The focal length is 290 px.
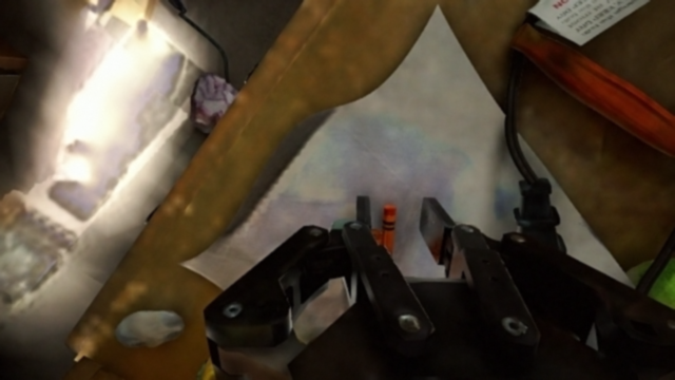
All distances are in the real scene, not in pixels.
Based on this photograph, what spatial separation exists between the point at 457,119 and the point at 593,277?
9.7cm

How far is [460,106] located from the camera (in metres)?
0.16

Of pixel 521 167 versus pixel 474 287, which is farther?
pixel 521 167

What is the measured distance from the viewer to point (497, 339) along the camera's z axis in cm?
6.9

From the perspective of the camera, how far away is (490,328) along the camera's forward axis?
0.233 ft

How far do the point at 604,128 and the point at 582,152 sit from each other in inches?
0.65

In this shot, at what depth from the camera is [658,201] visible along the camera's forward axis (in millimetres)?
180

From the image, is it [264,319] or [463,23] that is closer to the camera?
[264,319]

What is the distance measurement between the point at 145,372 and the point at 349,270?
23.3 cm

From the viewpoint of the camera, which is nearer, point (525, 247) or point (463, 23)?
point (525, 247)

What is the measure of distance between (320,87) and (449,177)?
0.09m

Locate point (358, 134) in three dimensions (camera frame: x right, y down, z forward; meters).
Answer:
(0.012, -0.032, 0.167)

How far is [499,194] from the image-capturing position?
0.18 meters

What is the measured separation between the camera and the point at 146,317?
20.4cm

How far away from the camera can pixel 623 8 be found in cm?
12.4

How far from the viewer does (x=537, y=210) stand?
0.519ft

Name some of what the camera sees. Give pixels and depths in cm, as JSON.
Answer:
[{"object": "orange crayon", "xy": [386, 219], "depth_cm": 17.7}]

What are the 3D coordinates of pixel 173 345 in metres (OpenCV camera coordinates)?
(-0.131, 0.124, 0.230)
